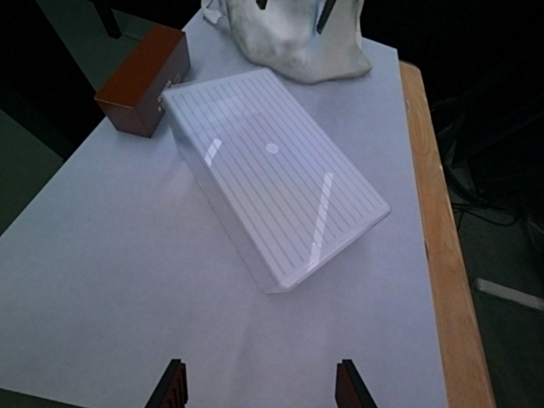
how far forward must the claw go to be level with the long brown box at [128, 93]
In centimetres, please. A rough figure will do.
Roughly 16 cm

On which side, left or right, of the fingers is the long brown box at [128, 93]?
Left

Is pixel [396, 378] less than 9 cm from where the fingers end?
No

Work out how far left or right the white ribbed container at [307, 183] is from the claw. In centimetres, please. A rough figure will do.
5 cm to the right

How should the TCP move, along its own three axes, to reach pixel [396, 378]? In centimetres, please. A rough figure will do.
14 cm to the right, 11 cm down, 8 cm forward

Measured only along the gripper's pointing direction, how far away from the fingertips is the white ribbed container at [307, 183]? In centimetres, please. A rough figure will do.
Roughly 11 cm

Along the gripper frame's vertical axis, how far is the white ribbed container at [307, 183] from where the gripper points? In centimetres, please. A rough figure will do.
9 cm up

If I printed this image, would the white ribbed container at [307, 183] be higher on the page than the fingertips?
Yes

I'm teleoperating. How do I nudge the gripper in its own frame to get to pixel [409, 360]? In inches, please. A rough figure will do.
6 in to the right, 4 in down, 4 in forward

